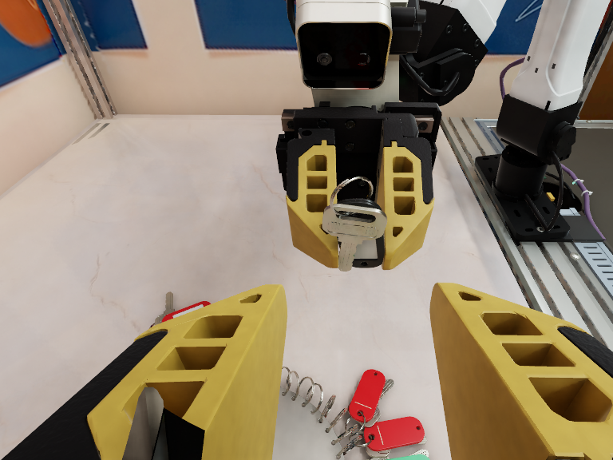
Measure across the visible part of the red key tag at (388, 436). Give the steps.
Physical span: about 5.6 cm
Opposite edges: (360, 447), (422, 425)
Apparent span = sqrt((422 - 360)^2 + (447 - 425)^2) = 66 px
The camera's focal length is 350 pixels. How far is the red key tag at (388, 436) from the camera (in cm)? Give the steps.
Depth = focal length * physical span / apparent span = 350 * 5.6 / 66 = 29.7 cm
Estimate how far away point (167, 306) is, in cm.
38.4
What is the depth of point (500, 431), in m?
0.061
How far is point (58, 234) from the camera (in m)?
0.475
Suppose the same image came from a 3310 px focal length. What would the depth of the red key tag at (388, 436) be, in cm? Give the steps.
Depth = focal length * physical span / apparent span = 3310 * 5.6 / 66 = 280.8 cm
